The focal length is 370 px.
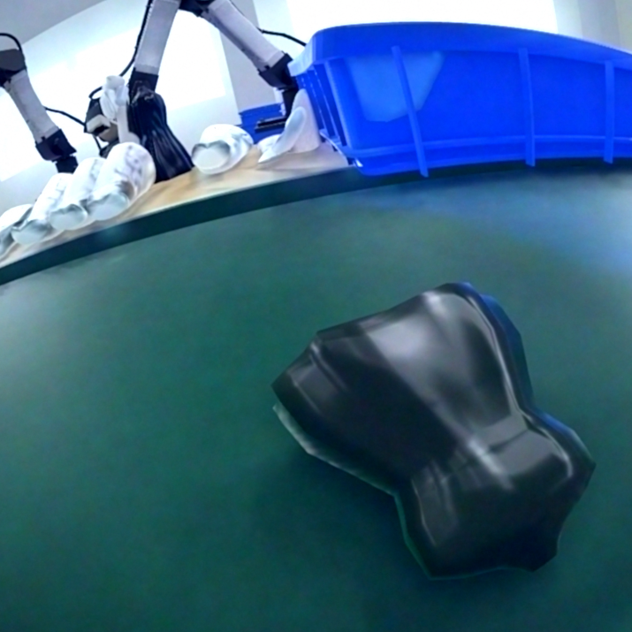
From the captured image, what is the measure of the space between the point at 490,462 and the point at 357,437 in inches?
1.14

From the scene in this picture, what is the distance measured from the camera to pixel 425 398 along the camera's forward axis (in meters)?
0.074

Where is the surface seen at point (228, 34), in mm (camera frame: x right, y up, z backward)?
(-169, 590, -605)

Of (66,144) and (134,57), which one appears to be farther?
(66,144)

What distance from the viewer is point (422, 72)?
26.1 centimetres

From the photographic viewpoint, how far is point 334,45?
0.233 meters

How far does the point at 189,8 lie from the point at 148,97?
359 millimetres

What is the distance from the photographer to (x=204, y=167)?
0.381 meters

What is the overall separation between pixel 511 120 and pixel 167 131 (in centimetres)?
46.2

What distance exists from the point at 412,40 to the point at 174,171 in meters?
0.379

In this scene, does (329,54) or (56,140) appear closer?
(329,54)

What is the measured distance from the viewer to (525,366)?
85 millimetres

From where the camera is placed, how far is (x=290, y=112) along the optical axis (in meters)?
0.746

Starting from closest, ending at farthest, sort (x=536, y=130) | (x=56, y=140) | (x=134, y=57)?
(x=536, y=130), (x=134, y=57), (x=56, y=140)

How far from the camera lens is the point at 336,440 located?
80mm

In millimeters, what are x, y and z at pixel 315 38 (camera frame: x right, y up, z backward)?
(4, 217, -235)

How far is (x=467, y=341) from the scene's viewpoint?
8.2 cm
